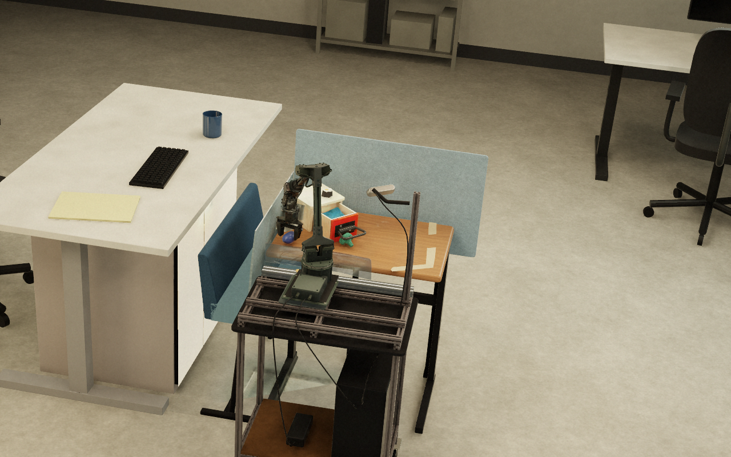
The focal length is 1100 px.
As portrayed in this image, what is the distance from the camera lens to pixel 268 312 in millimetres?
3446

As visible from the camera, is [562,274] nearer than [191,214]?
No

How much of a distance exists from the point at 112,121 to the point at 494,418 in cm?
198.8

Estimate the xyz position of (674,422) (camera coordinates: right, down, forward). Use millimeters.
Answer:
(1180, 740, 4177)

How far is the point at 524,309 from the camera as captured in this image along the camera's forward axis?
486.9 centimetres

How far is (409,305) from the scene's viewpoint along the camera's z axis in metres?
3.497

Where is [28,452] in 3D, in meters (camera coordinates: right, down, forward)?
(-1.153, 0.764, 3.744)

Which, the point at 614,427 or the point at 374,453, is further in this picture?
the point at 614,427

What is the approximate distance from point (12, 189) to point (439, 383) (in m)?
1.766

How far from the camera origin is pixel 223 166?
4250mm

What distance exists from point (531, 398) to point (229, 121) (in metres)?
1.713

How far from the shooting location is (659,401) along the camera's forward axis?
4295 millimetres

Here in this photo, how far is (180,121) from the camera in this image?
15.249ft

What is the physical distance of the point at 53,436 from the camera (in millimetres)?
3832

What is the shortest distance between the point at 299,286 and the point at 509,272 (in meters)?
1.981

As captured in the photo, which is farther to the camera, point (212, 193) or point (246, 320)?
point (212, 193)

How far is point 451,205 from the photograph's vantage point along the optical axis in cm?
398.2
